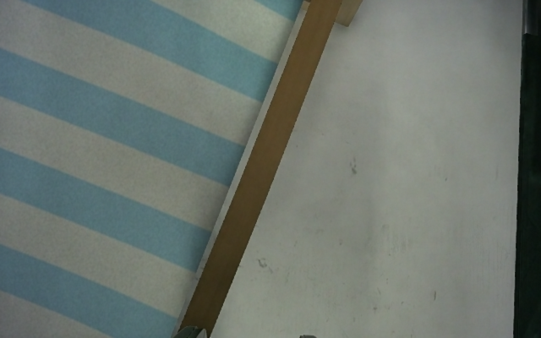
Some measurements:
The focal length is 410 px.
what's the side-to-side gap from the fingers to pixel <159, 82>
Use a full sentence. The left/right gap between the gripper fingers and pixel <159, 82> measures 4.4 cm left.
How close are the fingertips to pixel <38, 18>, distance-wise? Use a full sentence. The separation between the fingertips and pixel <38, 18> measures 15.3 cm.
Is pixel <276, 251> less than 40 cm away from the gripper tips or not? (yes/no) Yes.
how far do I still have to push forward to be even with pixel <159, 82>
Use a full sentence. In the pointing direction, the distance still to close between the jaws and pixel <159, 82> is 8.8 cm.
